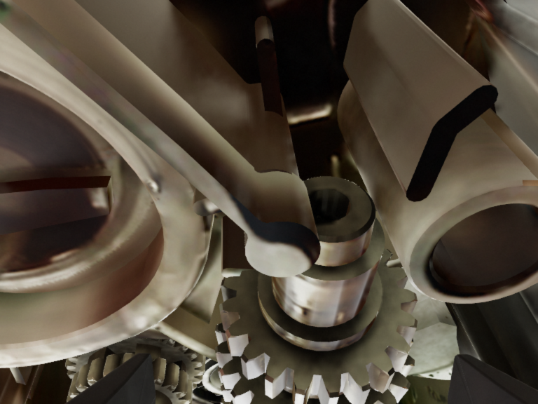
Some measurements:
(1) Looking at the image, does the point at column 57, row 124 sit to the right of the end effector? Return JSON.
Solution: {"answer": false}
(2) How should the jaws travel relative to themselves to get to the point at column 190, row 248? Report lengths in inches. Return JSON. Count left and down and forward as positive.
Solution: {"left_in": 1.0, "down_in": -1.0, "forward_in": 0.5}
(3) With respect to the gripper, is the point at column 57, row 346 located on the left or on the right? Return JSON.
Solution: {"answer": "left"}
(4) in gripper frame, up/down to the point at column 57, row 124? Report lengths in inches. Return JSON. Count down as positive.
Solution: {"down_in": -2.1}
